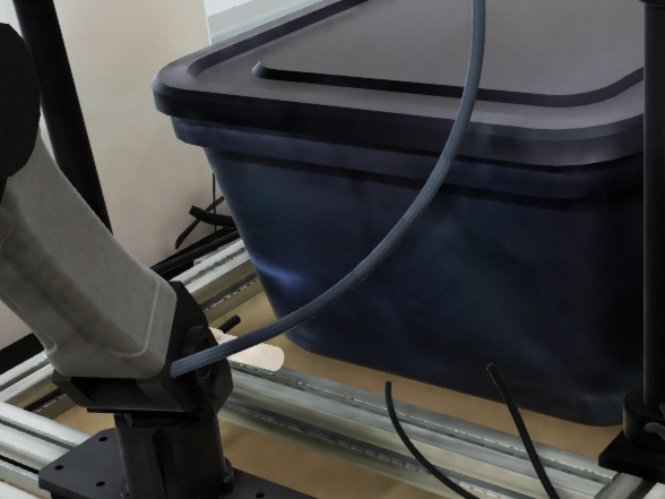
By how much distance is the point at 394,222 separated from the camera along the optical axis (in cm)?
91.5

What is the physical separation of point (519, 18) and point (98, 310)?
510mm

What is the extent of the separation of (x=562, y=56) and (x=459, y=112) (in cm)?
19.8

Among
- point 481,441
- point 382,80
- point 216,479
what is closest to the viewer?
point 216,479

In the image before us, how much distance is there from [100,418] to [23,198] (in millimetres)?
477

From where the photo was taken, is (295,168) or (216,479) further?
(295,168)

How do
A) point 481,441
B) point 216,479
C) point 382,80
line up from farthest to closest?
point 382,80 > point 481,441 > point 216,479

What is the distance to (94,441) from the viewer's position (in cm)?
88.2

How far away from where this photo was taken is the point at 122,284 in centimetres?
67.9

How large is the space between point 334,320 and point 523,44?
9.95 inches

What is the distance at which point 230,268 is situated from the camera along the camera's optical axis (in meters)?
1.155

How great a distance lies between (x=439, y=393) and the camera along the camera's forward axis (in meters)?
0.994

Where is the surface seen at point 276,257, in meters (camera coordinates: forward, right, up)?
(1.017, -0.043, -0.006)

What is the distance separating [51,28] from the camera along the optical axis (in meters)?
0.959

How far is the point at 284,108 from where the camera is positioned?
0.893 m

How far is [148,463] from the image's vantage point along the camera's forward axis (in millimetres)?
774

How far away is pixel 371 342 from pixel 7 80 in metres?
0.528

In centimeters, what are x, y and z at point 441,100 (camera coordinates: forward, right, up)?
(88.3, 7.3, 10.0)

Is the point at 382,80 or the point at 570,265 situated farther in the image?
the point at 382,80

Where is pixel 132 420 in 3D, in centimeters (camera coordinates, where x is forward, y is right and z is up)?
(77.4, -11.8, -10.1)

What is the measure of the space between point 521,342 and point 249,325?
30.4 centimetres

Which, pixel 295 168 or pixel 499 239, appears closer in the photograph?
pixel 499 239

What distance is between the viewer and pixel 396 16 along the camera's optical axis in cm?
109.2
